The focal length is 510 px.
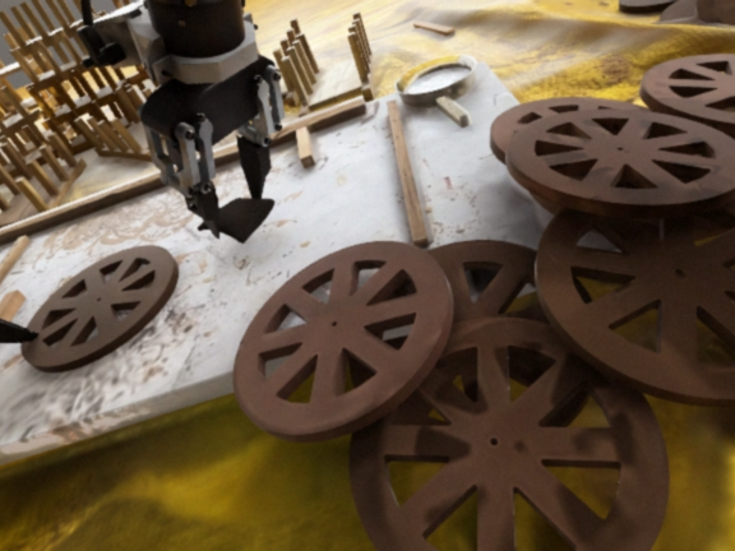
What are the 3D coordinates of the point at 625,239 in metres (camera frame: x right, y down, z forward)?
(0.128, -0.018, 0.254)

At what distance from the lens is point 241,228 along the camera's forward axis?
385 mm

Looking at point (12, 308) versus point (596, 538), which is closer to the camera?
point (596, 538)

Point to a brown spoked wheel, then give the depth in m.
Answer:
(100,308), 0.396 m

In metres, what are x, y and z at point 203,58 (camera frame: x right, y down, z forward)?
(-0.088, -0.117, 0.276)

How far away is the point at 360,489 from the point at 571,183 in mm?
183

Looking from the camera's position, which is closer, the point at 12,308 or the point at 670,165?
the point at 670,165

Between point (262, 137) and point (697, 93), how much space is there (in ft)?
1.006

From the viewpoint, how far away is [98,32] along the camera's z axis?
0.309 meters

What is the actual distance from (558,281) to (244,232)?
0.232 meters

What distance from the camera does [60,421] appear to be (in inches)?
12.77

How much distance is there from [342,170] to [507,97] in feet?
0.522

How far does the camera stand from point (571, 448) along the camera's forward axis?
207 mm

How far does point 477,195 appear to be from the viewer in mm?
358

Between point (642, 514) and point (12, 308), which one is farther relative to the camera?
point (12, 308)

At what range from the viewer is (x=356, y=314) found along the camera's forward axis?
0.928 ft

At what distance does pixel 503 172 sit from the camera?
14.51 inches

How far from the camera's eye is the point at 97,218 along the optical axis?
0.552 metres

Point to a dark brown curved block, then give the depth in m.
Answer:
(234,221), 0.392 m
